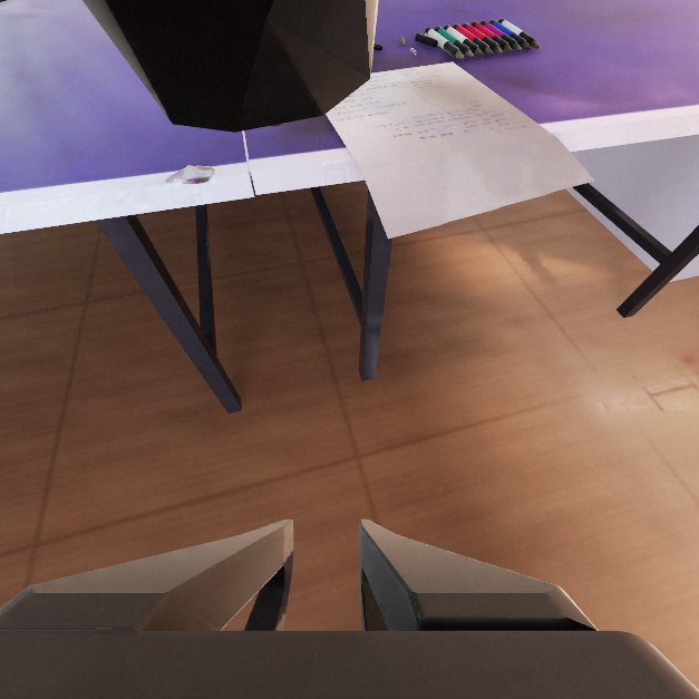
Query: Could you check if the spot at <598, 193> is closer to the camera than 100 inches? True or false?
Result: True
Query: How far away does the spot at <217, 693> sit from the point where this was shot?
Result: 1.1 inches
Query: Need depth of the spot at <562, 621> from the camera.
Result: 1.4 inches
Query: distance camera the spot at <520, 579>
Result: 1.7 inches
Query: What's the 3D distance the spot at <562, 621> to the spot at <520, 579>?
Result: 0.3 inches
